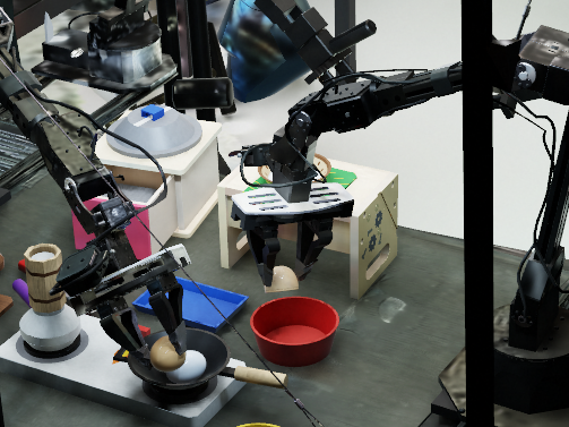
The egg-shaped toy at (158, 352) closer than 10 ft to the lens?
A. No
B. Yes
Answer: B. Yes
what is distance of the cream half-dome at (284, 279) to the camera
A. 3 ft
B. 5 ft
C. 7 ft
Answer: C. 7 ft
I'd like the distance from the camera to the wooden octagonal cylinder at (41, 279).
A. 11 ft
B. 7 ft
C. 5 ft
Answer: B. 7 ft
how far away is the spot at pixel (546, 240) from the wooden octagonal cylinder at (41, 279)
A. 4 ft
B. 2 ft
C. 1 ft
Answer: B. 2 ft
